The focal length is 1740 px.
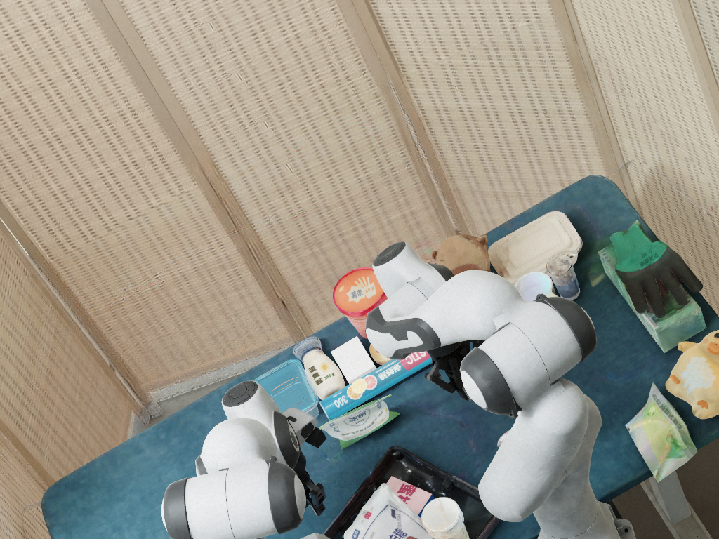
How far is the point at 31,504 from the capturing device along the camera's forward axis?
154.02 inches

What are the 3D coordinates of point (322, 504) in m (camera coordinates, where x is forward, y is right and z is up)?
(3.255, -0.069, -0.439)

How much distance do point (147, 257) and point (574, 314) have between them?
187.2 centimetres

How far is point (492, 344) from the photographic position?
2612 mm

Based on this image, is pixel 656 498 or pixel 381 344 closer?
pixel 381 344

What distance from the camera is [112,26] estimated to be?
377.1 cm

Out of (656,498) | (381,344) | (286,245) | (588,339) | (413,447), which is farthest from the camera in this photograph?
(286,245)

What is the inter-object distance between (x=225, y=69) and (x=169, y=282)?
0.68 m

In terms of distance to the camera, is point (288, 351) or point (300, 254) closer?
point (288, 351)

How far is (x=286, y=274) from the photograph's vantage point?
4.40 metres

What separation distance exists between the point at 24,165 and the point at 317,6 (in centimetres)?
78.0

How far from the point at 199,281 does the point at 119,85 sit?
664 millimetres

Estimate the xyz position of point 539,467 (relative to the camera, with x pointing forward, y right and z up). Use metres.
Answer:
(2.777, 0.287, -0.315)

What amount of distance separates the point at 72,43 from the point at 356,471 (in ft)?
3.73

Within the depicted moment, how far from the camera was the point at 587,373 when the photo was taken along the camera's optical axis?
11.166 feet

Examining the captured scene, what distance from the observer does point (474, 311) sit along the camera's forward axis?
2.65 metres

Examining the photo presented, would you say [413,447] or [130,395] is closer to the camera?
[413,447]

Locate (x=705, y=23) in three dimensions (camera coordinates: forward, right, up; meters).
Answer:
(3.179, 0.631, 0.449)

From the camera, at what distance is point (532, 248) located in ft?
11.66

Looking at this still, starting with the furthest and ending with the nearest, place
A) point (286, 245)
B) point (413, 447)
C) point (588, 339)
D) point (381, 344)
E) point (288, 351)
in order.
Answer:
1. point (286, 245)
2. point (288, 351)
3. point (413, 447)
4. point (381, 344)
5. point (588, 339)

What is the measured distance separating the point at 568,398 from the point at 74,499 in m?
1.38

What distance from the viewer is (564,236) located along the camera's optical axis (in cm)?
354.3

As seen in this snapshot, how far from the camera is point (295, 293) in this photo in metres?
4.46
